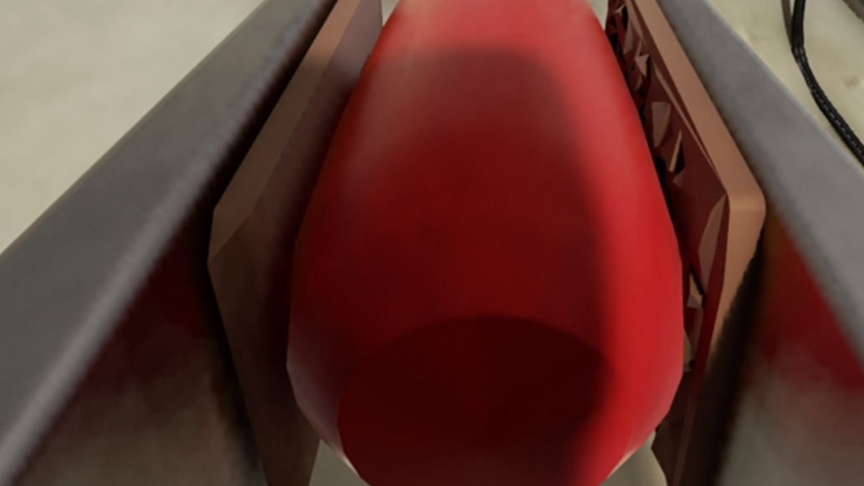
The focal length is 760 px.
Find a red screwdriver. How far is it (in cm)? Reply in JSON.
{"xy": [539, 374], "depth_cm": 3.6}
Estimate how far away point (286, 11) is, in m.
0.06
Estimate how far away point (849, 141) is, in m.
0.34
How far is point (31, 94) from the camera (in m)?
0.23
